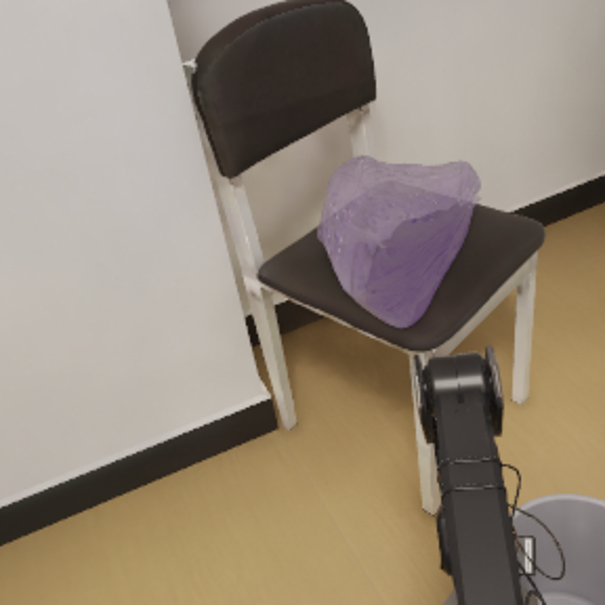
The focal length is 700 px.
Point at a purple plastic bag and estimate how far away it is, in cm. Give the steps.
Position in the image: (412, 225)
Edge pixels: (323, 204), (456, 254)
Apparent size = sqrt((456 - 323)^2 + (254 - 204)^2) = 142 px
Physical size: about 23.4 cm
Distance = focal length * physical size / apparent size = 700 * 23.4 / 142 = 115.4 cm
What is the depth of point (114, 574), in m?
1.248
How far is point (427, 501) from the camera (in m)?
1.264
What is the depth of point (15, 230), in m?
1.038
